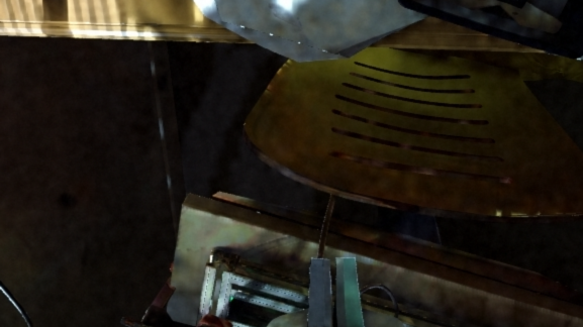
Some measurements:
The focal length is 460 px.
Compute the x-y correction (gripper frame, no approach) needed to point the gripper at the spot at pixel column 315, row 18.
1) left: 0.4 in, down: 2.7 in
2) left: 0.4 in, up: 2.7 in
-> 2
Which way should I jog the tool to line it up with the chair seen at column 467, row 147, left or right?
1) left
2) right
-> 2
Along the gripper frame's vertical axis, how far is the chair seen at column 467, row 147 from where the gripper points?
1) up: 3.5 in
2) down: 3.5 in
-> 2
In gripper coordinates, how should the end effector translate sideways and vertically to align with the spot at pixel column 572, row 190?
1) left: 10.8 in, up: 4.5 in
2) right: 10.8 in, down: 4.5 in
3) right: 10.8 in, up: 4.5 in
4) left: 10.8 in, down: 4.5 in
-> 2
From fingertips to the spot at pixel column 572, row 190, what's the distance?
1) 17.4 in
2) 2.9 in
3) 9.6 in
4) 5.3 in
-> 1
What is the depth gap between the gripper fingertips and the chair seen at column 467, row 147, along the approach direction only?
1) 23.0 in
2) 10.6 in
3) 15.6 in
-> 3
